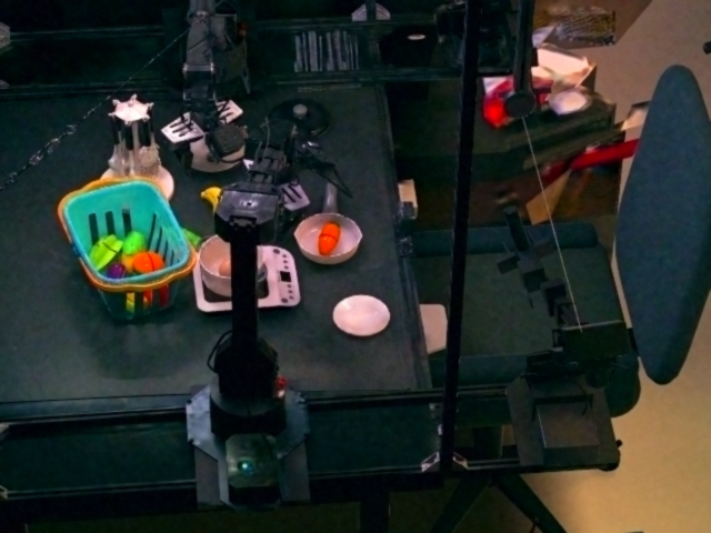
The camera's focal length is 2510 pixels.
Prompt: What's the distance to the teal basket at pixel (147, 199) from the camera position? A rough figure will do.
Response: Around 4.5 metres

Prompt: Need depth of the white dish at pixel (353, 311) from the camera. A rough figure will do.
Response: Around 4.4 metres

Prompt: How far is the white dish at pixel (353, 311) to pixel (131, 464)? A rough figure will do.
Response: Around 0.5 metres

